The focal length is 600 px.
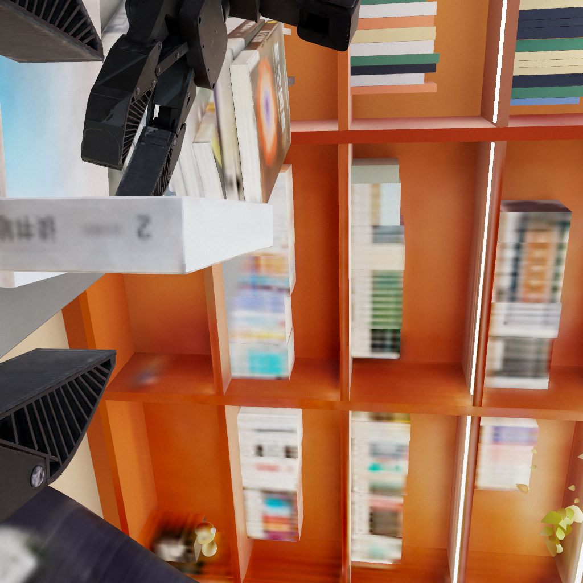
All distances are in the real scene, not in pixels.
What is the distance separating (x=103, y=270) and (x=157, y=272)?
1.8cm

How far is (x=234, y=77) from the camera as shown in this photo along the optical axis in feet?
2.025

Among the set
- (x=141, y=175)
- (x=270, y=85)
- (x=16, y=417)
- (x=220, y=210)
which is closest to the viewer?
(x=16, y=417)

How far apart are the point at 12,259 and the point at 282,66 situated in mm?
679

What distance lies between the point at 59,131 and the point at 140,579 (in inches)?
25.05

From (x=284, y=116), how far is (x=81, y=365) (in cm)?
71.2

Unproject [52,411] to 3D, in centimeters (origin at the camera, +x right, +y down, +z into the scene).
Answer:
(-5.9, 2.9, 14.8)

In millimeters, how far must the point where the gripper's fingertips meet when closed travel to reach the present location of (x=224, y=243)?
53

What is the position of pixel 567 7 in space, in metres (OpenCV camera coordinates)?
(0.723, -0.744, 1.577)

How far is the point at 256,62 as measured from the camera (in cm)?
64.6

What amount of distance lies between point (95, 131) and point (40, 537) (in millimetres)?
601

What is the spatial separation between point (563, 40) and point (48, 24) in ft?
5.780

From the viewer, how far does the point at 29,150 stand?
16.22 inches

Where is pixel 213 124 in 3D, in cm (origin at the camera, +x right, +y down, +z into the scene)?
(-8.8, -18.7, 67.3)

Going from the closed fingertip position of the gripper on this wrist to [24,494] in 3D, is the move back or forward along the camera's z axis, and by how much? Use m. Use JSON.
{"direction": "back", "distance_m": 0.058}

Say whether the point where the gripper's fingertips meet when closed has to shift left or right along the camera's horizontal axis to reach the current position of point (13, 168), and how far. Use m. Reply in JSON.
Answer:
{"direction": "left", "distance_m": 0.119}

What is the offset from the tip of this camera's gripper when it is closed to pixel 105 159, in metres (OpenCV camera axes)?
(-0.051, -0.061, 0.175)

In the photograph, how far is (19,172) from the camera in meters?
0.402

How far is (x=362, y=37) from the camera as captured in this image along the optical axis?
165.9 cm

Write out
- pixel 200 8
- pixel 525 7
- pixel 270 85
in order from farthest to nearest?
pixel 525 7
pixel 270 85
pixel 200 8

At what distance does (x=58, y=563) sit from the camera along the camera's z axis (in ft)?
2.460

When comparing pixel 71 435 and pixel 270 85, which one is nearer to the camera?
pixel 71 435

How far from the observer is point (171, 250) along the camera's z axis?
186mm

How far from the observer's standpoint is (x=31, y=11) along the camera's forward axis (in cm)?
13.6

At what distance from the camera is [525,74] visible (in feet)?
5.381

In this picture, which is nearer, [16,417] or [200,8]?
[16,417]

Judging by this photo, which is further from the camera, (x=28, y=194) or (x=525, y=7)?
(x=525, y=7)
